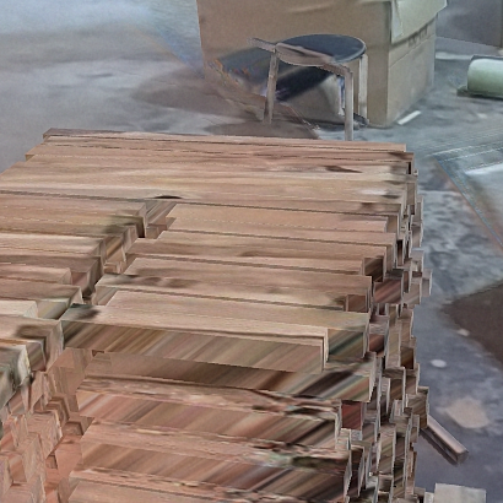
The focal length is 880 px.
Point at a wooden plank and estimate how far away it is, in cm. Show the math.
Position in the image: (146, 326)
Edge pixels: (61, 323), (328, 351)
Apparent size = √((328 − 61)² + (351 − 323)²) = 268 px
Real size ≈ 22.5 cm
Depth = focal length × real size ÷ apparent size = 880 × 22.5 ÷ 268 = 73.9 cm
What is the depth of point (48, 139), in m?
1.122
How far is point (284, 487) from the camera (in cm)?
69.5
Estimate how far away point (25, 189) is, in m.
0.974
